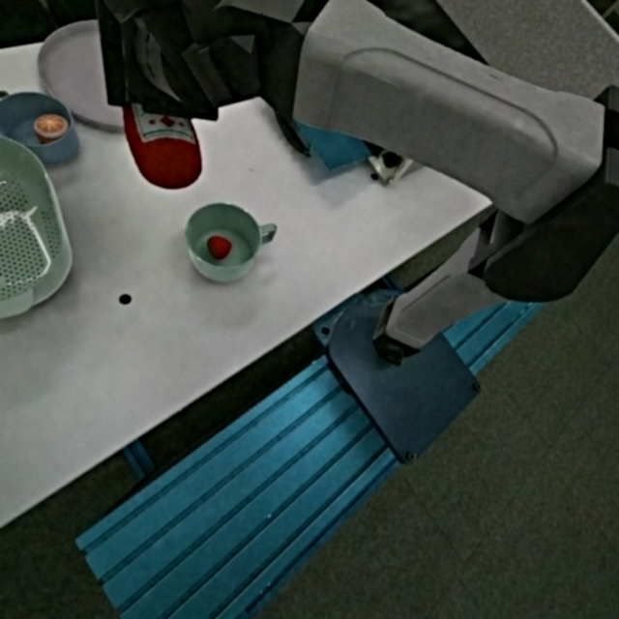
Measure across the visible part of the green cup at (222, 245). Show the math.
True span ≈ 13.6 cm
Opposite edges: (206, 277), (241, 208)
Span in pixels = √((241 - 206)² + (277 - 208)²) = 77 px
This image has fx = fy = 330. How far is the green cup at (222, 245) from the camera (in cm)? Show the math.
Depth = focal length × true span / span in pixels = 330 × 13.6 / 77 = 58.3 cm
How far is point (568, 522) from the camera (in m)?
1.326
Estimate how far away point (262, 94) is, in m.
0.221
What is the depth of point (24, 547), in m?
0.866
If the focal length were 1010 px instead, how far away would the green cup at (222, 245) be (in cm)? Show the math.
Depth = focal length × true span / span in pixels = 1010 × 13.6 / 77 = 178.4 cm
